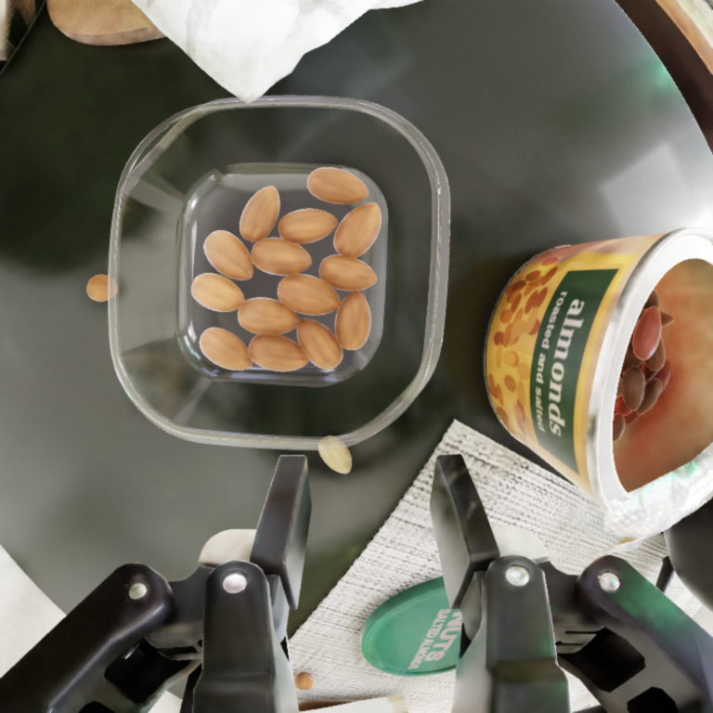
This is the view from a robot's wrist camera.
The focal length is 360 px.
Depth estimate for the almond at (254,226), please. (in centimetres)
10.2
Work out how far the almond at (254,226) is from pixel (67,129). (in centimetres)
10.6
Tell me the distance from the viewpoint to pixel (126,537). (in centimetres)
12.8
What distance separates pixel (67,129) from the camera (centimetres)?
9.5
I need to know which is nearer the camera, pixel (460,414) or pixel (673,483).
pixel (673,483)
What's the z-distance of pixel (509,84) from the camera (centimetres)?
10.6
